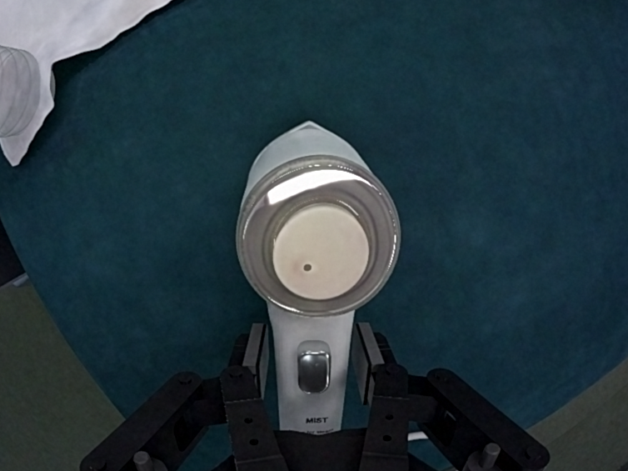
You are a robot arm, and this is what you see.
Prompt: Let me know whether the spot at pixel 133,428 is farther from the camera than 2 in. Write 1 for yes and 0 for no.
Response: 1

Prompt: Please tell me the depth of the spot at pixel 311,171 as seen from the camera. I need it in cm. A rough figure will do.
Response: It's roughly 11 cm from the lens.

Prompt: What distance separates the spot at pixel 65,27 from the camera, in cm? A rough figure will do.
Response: Maybe 17 cm.

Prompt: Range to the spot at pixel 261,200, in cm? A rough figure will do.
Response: It's 11 cm away.

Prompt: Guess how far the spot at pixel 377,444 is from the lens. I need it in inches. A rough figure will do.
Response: It's about 3 in away.

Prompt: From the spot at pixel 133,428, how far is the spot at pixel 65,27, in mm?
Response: Approximately 239 mm.

